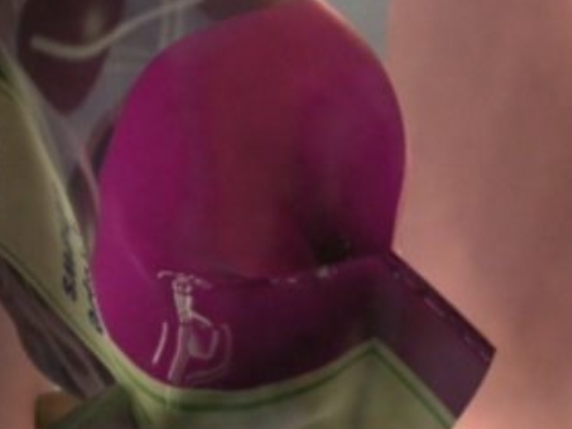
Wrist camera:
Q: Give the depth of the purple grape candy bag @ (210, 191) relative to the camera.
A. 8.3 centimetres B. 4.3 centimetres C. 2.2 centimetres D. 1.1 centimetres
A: A. 8.3 centimetres
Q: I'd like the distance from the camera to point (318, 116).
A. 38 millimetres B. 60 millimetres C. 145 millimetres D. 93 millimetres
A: D. 93 millimetres
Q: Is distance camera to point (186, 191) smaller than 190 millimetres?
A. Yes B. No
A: A. Yes
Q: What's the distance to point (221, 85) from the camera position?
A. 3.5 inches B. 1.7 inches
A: A. 3.5 inches
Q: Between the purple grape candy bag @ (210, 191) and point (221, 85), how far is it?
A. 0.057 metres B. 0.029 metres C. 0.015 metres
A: C. 0.015 metres
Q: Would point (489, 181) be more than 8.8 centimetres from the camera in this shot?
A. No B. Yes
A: B. Yes
